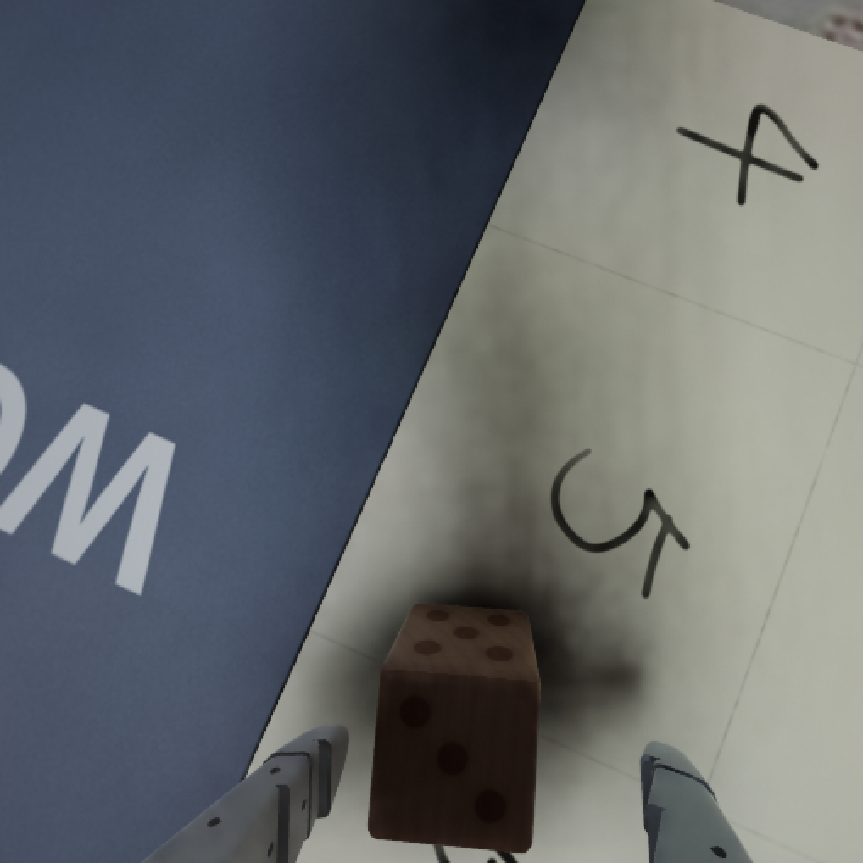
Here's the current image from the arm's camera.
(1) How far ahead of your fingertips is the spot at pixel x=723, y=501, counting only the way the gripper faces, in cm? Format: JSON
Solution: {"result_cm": 1.8}
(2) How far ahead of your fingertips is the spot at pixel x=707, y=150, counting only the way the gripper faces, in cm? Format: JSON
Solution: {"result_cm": 1.8}
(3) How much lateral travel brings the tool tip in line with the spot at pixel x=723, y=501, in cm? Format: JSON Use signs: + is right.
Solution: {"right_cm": 7.4}
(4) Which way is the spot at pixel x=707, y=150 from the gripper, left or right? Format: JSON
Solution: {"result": "right"}
